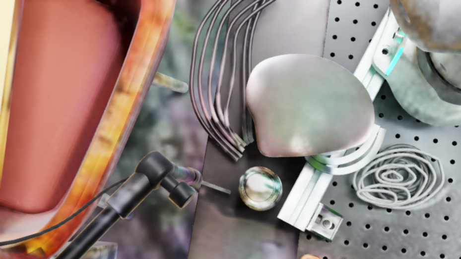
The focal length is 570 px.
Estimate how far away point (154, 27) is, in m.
0.802
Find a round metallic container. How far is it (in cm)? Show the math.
Location: (261, 184)
Opposite edges: (245, 203), (275, 173)
Size in pixels = √((275 - 245)² + (203 - 173)²) = 42 px
Physical size ≈ 5.5 cm
Distance from the camera = focal length × physical size / size in pixels = 570 × 5.5 / 42 = 74.6 cm
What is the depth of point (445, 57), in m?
0.556
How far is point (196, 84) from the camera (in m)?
1.586
